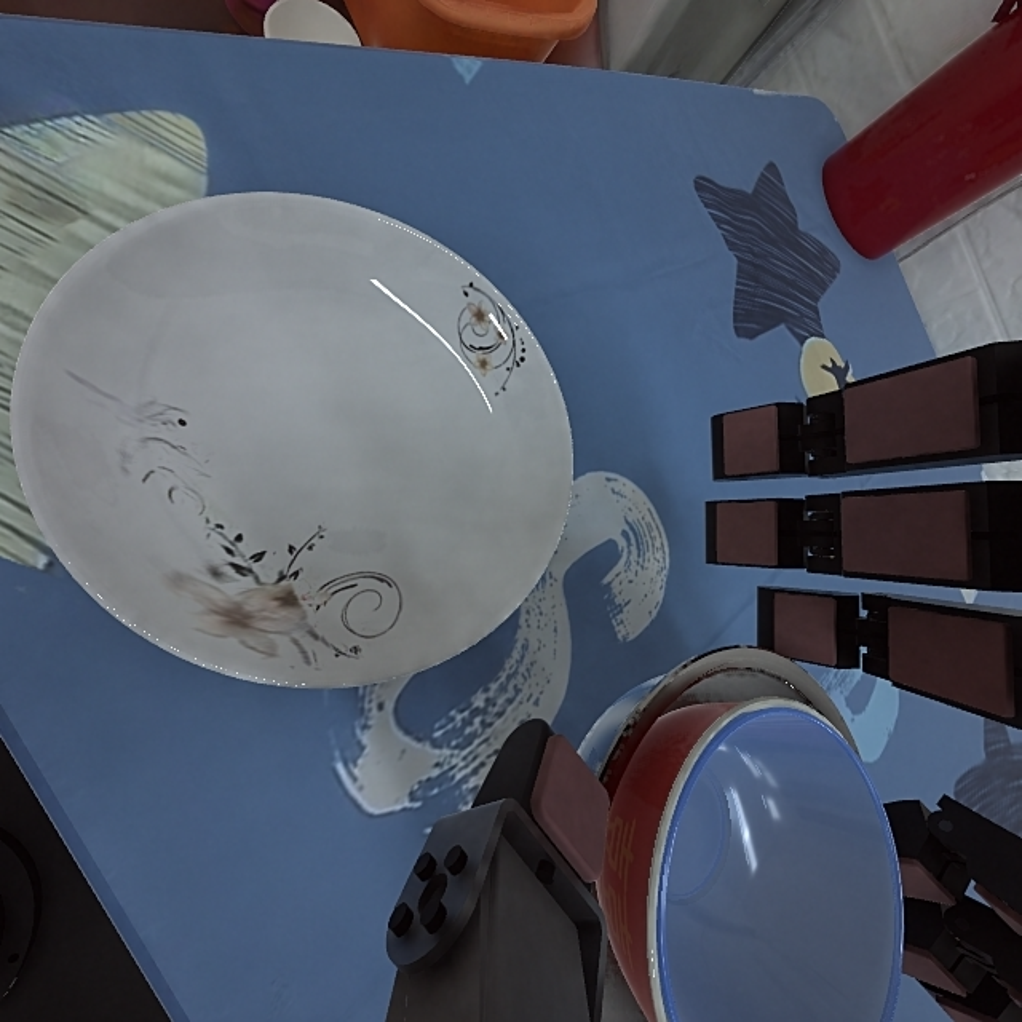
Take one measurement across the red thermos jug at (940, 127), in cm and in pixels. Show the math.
Real size ~ 12.2 cm
Opposite edges: (908, 92), (995, 189)
Size in the image = sqrt((995 - 908)**2 + (189 - 92)**2) = 130 px
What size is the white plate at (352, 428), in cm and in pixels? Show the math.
Real size ~ 17.0 cm
Opposite edges: (182, 659), (400, 222)
Size in the image = sqrt((400 - 182)**2 + (659 - 222)**2) = 488 px
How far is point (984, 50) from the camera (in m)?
0.346
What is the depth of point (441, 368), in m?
0.189
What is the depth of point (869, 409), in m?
0.126
